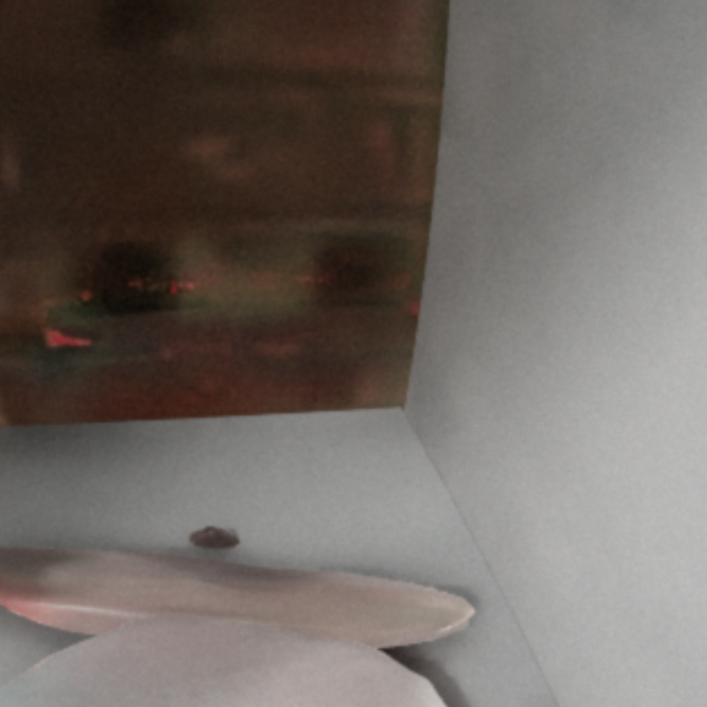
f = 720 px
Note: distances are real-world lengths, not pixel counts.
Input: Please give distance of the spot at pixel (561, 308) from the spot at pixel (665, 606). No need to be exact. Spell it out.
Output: seven centimetres
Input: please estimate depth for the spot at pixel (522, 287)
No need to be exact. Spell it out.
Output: eighteen centimetres
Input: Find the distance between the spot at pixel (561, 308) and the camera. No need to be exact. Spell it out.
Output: sixteen centimetres
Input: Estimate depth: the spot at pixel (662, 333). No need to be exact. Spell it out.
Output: thirteen centimetres
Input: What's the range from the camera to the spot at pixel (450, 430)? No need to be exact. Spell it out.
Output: twenty-three centimetres
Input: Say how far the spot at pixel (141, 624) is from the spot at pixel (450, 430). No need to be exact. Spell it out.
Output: twelve centimetres
